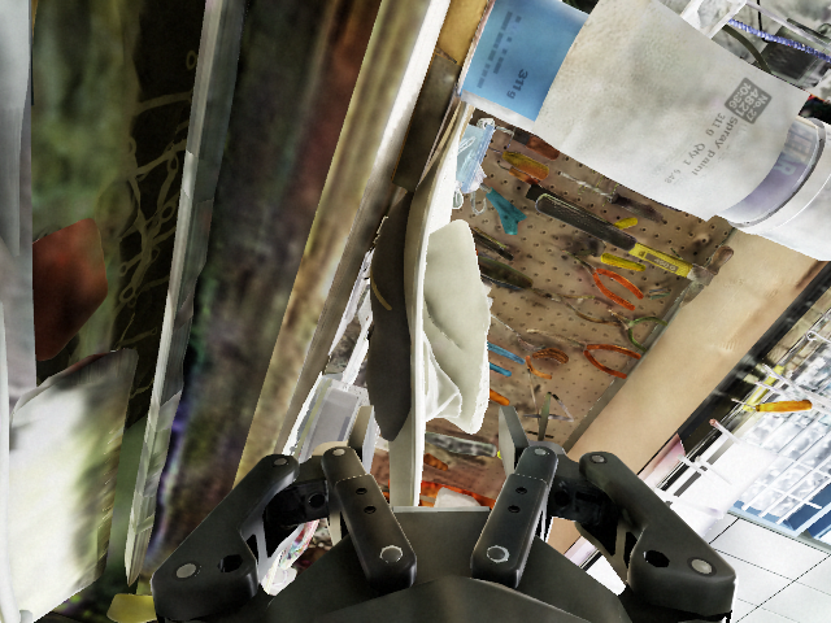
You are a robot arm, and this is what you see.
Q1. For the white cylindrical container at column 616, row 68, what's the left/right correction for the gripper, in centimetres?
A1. Right by 9.3 cm.

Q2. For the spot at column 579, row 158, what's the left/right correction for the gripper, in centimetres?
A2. Right by 8.2 cm.

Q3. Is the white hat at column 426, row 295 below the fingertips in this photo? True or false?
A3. False.

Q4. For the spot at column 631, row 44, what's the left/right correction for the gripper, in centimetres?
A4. Right by 9.9 cm.

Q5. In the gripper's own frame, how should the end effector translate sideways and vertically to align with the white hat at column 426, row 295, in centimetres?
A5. Left by 0.5 cm and up by 2.4 cm.

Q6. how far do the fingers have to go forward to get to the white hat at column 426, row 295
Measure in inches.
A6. 6.2 in.

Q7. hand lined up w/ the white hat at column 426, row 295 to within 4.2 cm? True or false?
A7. True.

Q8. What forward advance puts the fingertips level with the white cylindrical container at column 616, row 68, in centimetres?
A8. 7.4 cm.

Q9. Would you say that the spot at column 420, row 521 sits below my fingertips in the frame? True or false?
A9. True.

